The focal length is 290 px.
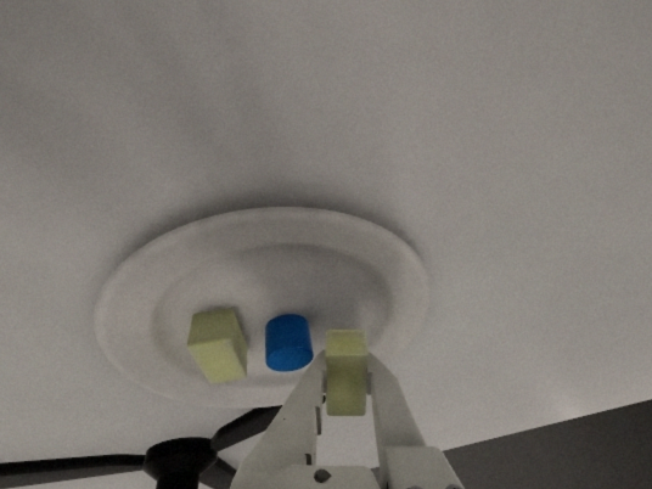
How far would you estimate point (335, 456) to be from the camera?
1.242 ft

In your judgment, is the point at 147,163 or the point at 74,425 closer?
the point at 147,163

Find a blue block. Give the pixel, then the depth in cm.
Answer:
[290,342], 14.9 cm

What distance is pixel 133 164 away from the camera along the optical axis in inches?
4.08

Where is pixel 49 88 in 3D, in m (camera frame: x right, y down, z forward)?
(-0.076, -0.043, 0.088)

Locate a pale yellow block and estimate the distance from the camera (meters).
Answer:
[353,349], 0.132 meters

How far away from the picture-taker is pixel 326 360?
130 millimetres

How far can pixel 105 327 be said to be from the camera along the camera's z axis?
0.430 ft

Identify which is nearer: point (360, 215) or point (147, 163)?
point (147, 163)

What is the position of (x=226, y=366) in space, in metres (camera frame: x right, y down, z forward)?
(-0.051, 0.065, 0.151)

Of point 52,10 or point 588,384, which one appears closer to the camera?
point 52,10

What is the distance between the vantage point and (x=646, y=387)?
46.7 cm

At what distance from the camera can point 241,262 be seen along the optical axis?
0.137 metres

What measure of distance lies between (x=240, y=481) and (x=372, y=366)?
0.069m

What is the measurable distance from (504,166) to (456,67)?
0.052 metres

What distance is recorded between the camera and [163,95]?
9.3cm

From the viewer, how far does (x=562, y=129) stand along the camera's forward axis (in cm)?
12.2

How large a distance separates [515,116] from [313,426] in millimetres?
140

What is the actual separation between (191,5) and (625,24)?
14.0 centimetres
